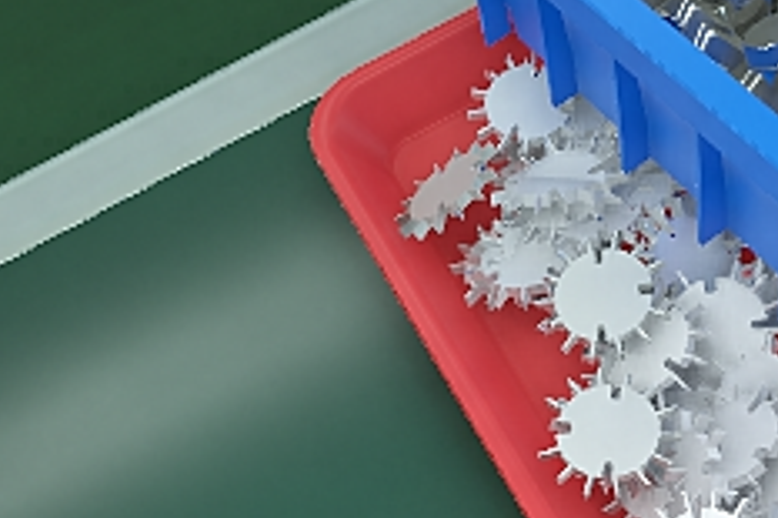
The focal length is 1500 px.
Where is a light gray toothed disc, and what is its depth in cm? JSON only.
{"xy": [425, 205], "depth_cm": 55.5}
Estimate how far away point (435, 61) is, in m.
0.594
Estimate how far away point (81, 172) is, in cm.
63.5
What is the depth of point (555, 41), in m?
0.523
